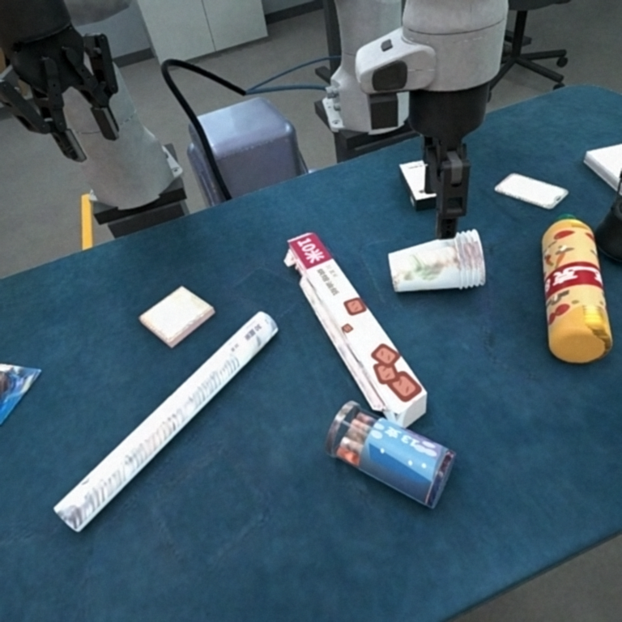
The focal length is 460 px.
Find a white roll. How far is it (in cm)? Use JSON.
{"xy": [129, 449], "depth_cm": 48.8}
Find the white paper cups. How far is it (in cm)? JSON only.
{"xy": [453, 269], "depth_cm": 57.8}
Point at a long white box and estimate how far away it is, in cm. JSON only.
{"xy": [368, 364], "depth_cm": 51.0}
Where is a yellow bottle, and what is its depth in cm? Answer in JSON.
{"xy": [563, 263], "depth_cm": 55.2}
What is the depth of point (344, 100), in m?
0.896
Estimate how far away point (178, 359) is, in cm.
60.9
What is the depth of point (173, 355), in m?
0.617
